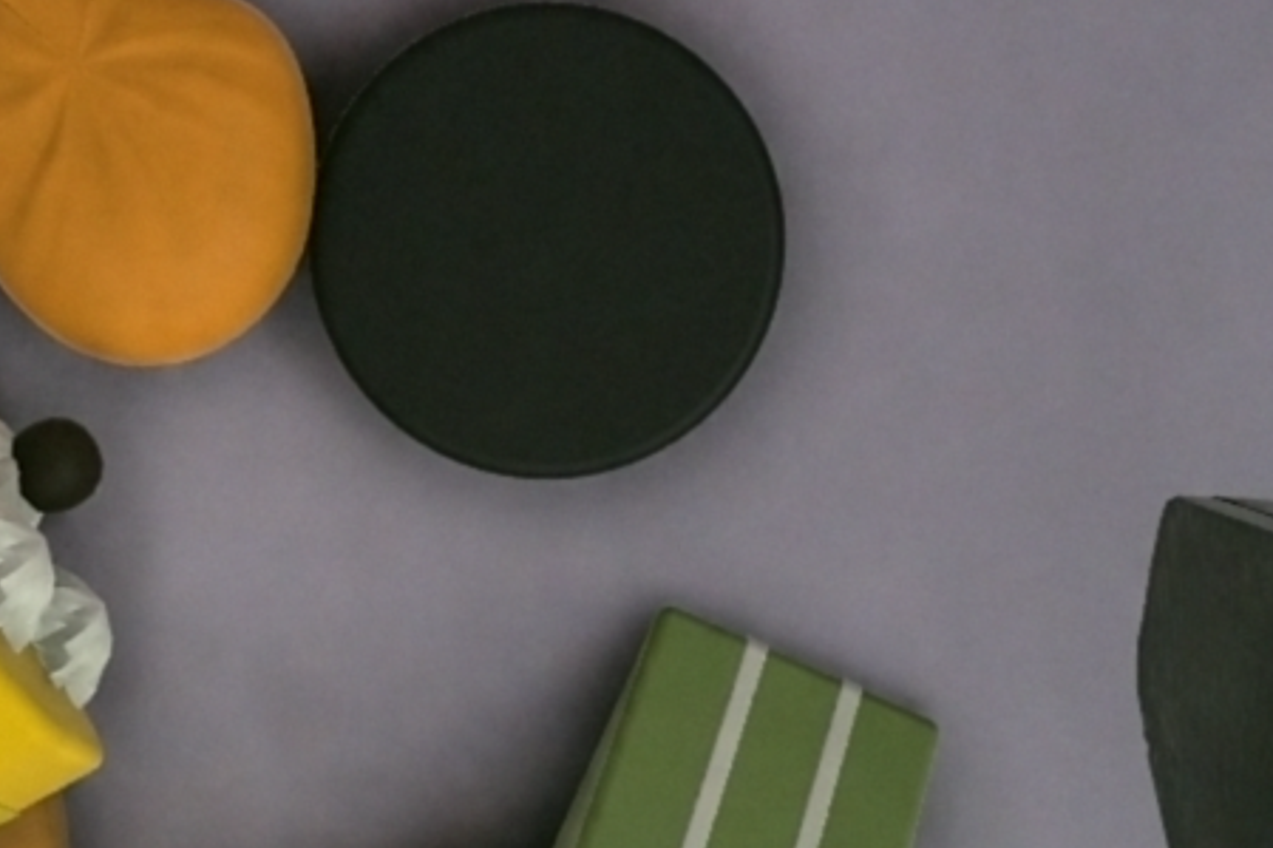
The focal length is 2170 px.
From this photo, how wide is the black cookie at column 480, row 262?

1.8 inches

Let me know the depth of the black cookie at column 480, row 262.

8.3 inches

